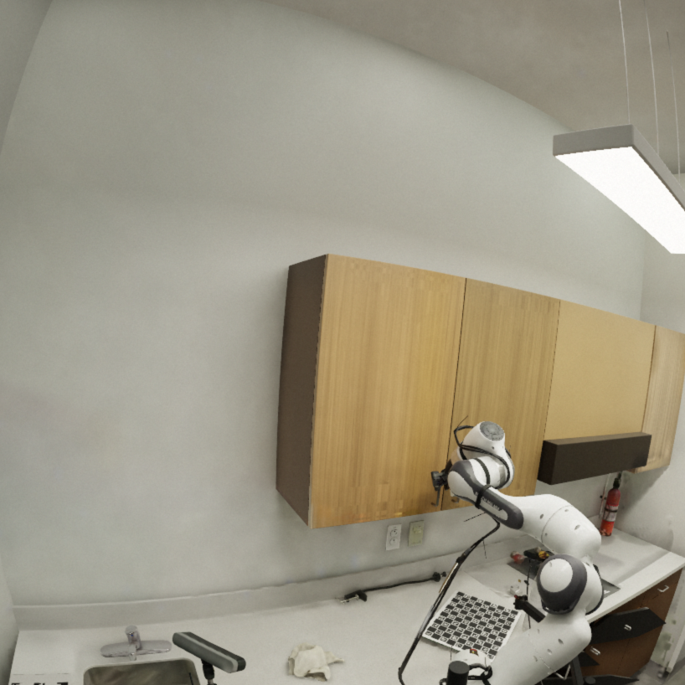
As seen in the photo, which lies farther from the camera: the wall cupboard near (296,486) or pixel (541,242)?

Pixel (541,242).

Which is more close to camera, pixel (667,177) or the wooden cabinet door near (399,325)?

Pixel (667,177).

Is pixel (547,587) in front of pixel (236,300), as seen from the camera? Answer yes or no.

Yes.

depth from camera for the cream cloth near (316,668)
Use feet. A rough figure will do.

4 ft.

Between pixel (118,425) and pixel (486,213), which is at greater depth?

Pixel (486,213).

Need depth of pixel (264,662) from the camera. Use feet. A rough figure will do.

4 ft.

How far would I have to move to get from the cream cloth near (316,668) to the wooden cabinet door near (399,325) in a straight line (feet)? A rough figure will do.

4 ft.

